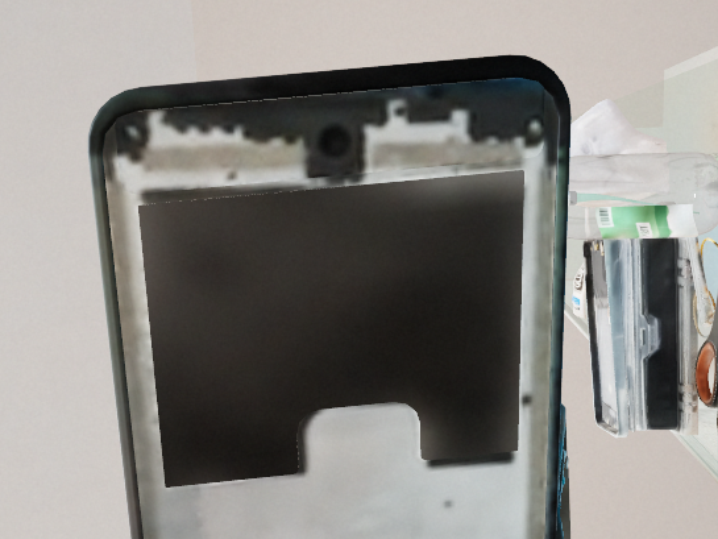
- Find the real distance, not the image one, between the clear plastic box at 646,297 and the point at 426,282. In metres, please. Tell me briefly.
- Around 0.453 m, point to point.
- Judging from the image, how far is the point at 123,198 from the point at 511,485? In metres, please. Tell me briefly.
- That's roughly 0.077 m.
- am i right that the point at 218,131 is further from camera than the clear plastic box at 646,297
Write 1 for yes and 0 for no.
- 0
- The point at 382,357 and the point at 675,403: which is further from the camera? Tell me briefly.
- Looks like the point at 675,403.
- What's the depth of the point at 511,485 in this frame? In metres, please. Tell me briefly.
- I'd say 0.112 m.
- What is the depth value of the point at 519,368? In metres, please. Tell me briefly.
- The camera is 0.107 m from the point at 519,368.
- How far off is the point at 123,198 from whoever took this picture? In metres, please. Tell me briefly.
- I'd say 0.100 m.
